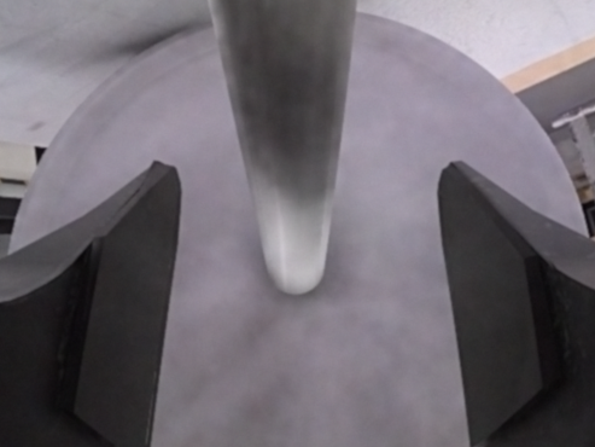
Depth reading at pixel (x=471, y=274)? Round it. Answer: 5in
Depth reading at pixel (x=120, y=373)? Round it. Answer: 4in
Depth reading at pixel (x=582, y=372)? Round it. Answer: 3in
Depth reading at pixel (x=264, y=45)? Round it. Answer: 3in
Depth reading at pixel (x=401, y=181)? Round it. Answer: 9in
